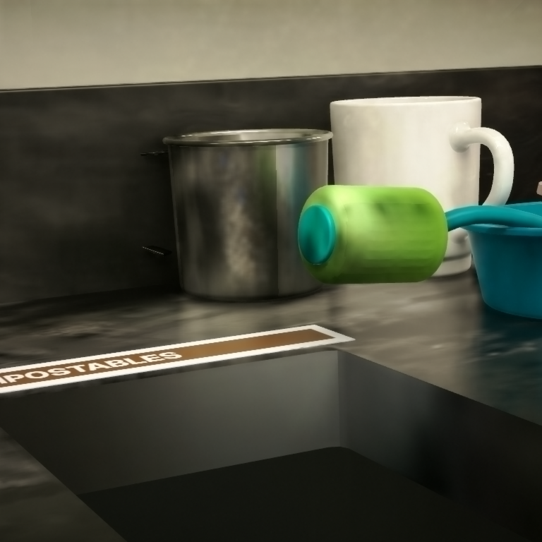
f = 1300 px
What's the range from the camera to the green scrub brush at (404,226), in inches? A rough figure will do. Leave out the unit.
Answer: 20
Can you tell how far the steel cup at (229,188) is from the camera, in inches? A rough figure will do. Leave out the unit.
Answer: 24
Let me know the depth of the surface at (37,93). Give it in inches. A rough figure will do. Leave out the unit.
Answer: 25
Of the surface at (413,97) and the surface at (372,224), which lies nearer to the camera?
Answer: surface at (372,224)
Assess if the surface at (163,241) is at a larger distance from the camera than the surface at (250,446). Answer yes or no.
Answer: Yes
